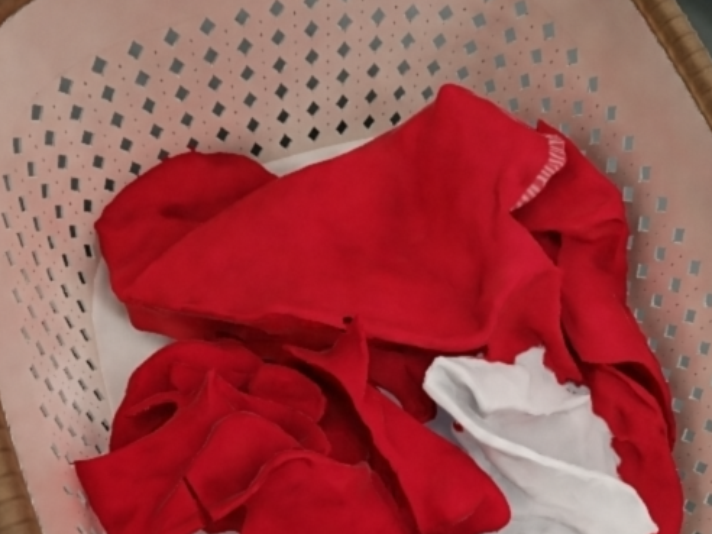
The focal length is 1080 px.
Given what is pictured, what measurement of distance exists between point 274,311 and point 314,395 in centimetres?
3.2

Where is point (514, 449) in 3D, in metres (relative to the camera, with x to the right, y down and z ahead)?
(0.051, 0.059, 0.342)

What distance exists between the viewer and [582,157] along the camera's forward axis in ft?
1.267

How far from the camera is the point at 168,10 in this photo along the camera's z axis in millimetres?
367

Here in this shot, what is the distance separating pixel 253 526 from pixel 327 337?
0.082 metres

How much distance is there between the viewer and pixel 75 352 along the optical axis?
0.408 metres

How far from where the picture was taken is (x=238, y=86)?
41.8cm

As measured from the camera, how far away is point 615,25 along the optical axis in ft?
1.179

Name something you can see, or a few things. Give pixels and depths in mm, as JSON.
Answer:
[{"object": "red garment", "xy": [358, 520], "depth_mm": 335}]

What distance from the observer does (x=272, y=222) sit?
0.398 m

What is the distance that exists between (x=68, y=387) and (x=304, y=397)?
0.264 ft

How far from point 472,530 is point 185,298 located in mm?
130

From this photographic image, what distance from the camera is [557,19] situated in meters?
0.384

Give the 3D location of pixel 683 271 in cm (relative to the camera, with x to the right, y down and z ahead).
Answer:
(11.5, 0.1, 37.1)

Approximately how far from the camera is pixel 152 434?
1.158ft
